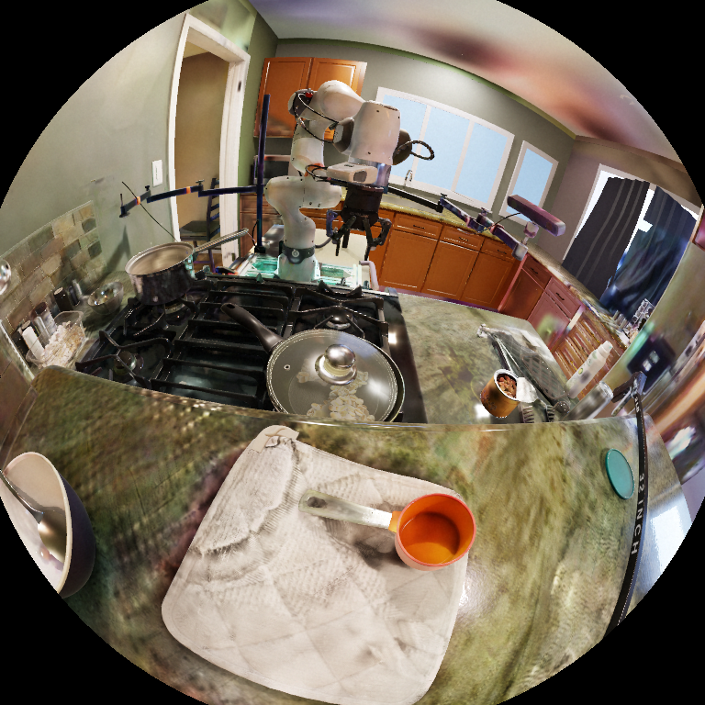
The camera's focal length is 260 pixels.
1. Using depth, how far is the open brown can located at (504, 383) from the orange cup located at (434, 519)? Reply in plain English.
approx 0.443m
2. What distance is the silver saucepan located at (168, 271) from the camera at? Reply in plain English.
Somewhere near 0.447m.
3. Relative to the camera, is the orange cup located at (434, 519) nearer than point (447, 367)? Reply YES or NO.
YES.
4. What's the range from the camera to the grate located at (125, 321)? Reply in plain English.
Its depth is about 0.431m.
